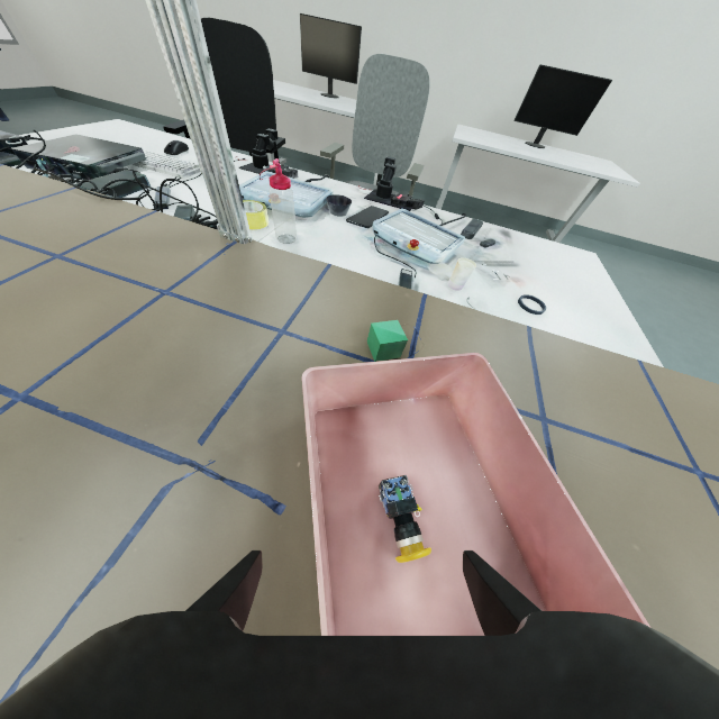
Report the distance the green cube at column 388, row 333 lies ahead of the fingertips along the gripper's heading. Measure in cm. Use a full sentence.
The approach-axis offset between the TCP and the green cube at column 388, row 333 is 30.4 centimetres.
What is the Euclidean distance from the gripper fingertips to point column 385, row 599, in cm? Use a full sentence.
Point column 385, row 599 sits 20.8 centimetres from the gripper's fingertips.
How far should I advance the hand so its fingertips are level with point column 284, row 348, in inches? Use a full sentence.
The along-axis distance from the fingertips to point column 284, row 348 works out to 12.5 inches.
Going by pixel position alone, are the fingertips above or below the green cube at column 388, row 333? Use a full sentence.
The fingertips appear below the green cube at column 388, row 333 in the picture.
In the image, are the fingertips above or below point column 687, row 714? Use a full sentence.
In the image, the fingertips are above point column 687, row 714.
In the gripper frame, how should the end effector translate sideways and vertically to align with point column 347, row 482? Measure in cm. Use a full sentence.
In the gripper frame, pointing the fingers straight at point column 347, row 482 calls for a shift of 1.6 centimetres left and 7.8 centimetres down.
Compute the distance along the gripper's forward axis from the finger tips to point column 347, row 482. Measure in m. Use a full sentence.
Along the gripper's pointing direction, point column 347, row 482 lies ahead of the fingertips by 0.192 metres.
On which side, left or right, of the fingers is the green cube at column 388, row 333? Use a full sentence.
In the photo, the green cube at column 388, row 333 is found to the right of the gripper.
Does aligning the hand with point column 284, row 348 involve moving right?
No
